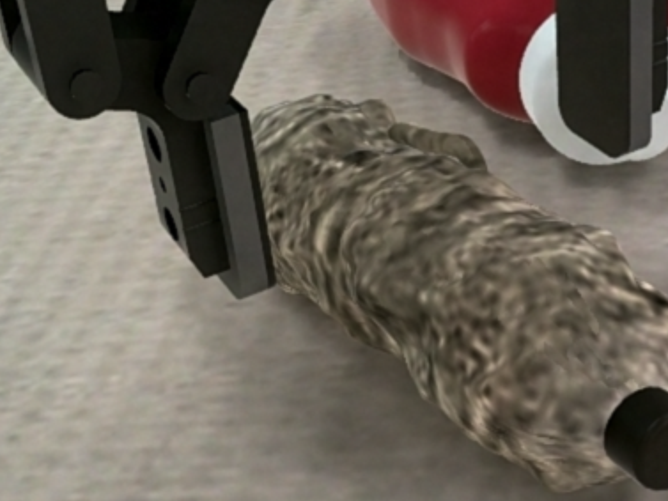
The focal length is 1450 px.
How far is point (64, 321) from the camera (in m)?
0.338
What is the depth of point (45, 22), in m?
0.213
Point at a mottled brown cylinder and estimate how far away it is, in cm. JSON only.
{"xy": [450, 238], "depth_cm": 25.6}
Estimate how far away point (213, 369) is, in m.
0.309
